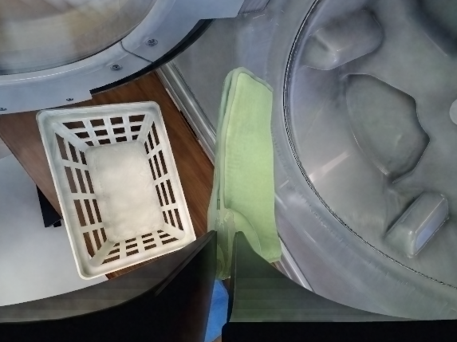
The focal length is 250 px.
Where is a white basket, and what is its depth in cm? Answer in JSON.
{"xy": [126, 218], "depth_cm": 28.0}
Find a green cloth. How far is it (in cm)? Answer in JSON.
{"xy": [240, 127], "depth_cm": 12.6}
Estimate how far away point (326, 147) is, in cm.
27.1
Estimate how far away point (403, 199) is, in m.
0.268
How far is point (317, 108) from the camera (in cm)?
25.2
